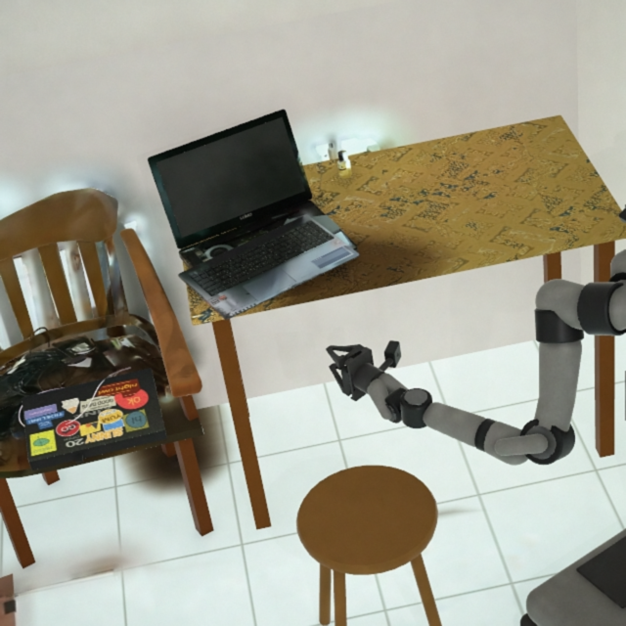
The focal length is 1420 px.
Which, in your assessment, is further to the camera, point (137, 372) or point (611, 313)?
point (137, 372)

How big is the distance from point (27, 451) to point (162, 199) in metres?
0.69

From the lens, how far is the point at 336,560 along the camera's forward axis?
2979mm

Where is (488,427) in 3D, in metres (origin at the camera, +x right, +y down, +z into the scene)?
(0.336, 0.220, 2.723)

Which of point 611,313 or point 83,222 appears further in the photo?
point 83,222

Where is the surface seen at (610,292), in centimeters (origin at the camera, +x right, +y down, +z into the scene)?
(52.8, -3.6, 252.0)

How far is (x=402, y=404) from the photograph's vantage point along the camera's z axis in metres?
2.81

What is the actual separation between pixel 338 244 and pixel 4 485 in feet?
3.42

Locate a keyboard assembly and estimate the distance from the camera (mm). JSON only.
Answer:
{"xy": [281, 265], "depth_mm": 3313}

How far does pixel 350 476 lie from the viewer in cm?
317.3

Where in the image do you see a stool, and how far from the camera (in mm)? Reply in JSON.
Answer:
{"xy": [398, 520], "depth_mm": 3047}

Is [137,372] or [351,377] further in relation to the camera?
[137,372]

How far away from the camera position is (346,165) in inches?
141.73

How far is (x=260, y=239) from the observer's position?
3.41 meters

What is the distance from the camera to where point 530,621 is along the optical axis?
323.3cm

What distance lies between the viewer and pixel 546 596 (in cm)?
317.5

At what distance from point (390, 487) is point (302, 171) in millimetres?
851

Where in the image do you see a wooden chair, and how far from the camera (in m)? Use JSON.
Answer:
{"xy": [67, 220], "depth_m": 3.583}

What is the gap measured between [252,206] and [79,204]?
1.459ft

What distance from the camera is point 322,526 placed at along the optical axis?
10.047ft

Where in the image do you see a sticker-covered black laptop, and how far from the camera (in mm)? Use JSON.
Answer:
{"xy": [116, 425], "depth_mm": 3481}
